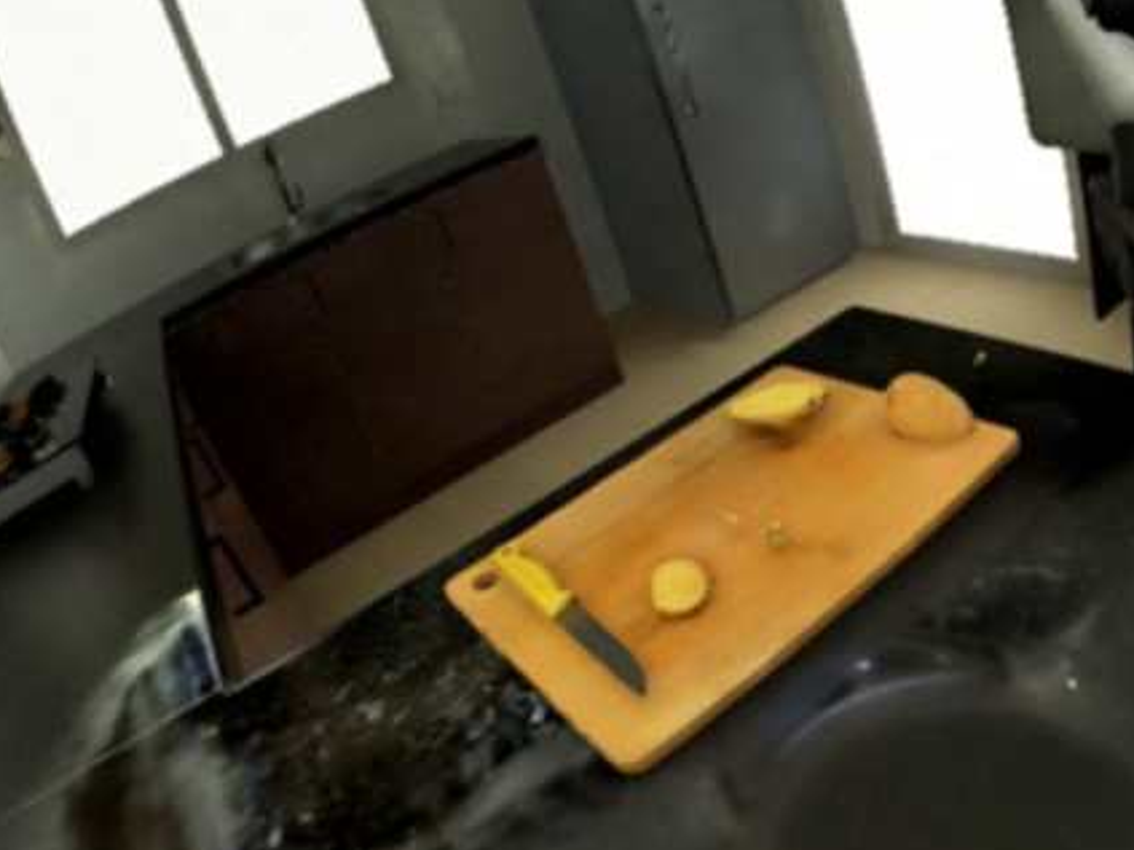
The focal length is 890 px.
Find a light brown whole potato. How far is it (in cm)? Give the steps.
Location: (942, 414)
Edge pixels: (885, 407), (967, 407)
Size in the image = 967 - 885 = 82 px
Real size ≈ 5.5 cm
Depth = focal length * real size / size in the image = 890 * 5.5 / 82 = 59.7 cm
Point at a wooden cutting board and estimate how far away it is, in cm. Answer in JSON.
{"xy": [754, 612], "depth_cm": 48.2}
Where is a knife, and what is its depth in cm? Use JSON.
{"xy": [564, 610], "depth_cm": 52.9}
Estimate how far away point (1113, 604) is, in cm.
40.4
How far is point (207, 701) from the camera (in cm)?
58.1
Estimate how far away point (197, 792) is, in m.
0.495
